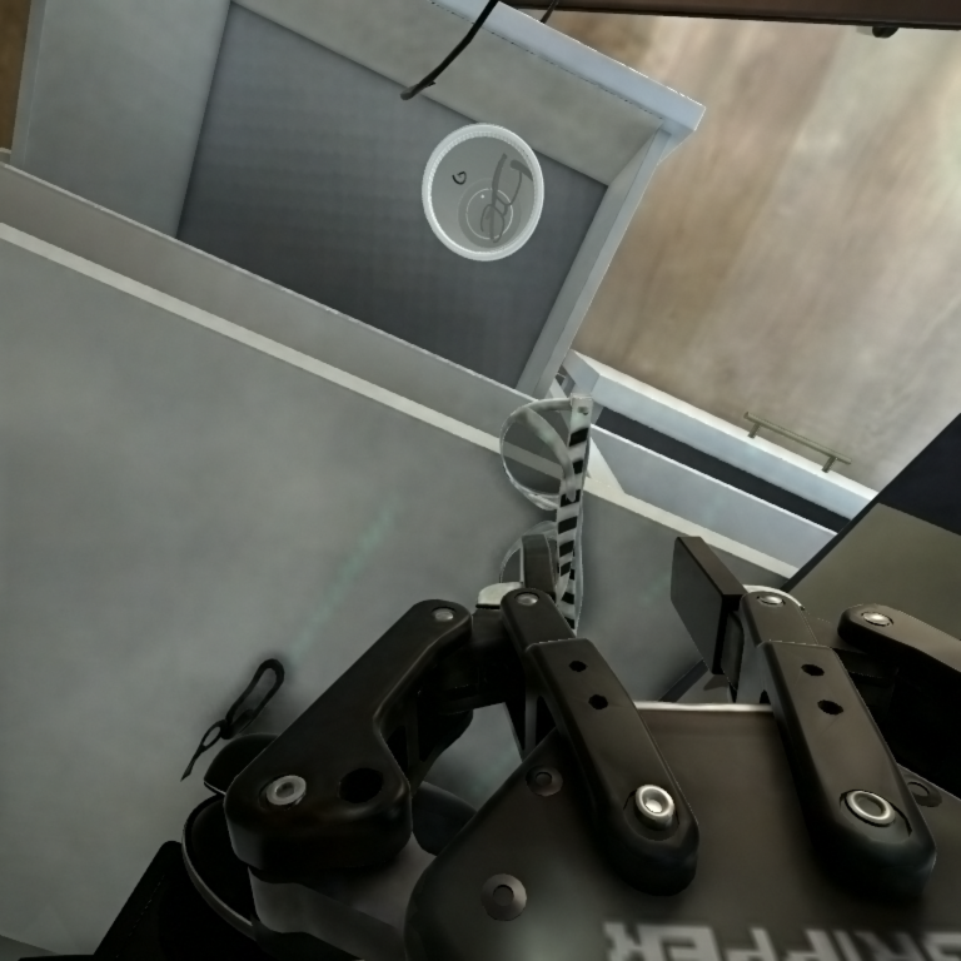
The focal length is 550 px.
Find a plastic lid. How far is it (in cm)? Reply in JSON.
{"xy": [477, 209], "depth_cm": 54.3}
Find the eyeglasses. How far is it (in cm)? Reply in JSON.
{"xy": [552, 443], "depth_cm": 22.9}
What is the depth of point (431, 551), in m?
0.273
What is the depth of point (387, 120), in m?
0.638
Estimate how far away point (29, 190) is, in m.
0.414
